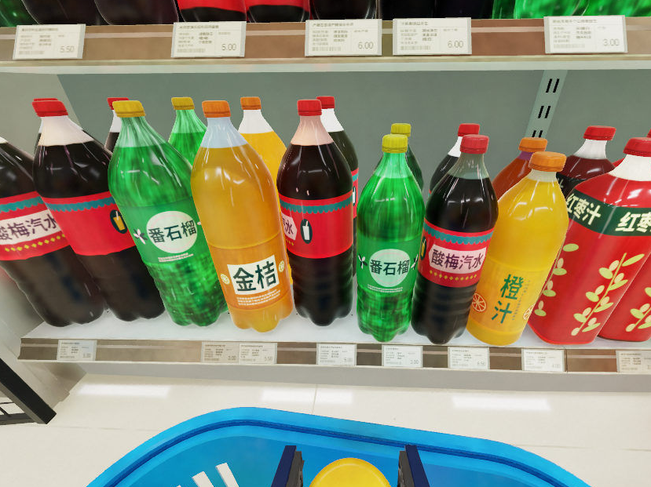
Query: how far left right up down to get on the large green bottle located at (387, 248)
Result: Right 44 millimeters, then up 53 millimeters.
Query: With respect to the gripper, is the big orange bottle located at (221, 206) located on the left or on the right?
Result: Left.
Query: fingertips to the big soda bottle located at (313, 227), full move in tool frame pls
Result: Left 51 millimeters, then up 78 millimeters, then forward 281 millimeters.
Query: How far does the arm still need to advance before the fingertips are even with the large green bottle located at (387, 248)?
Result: 257 millimeters.
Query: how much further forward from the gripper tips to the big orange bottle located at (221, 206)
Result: 255 millimeters.
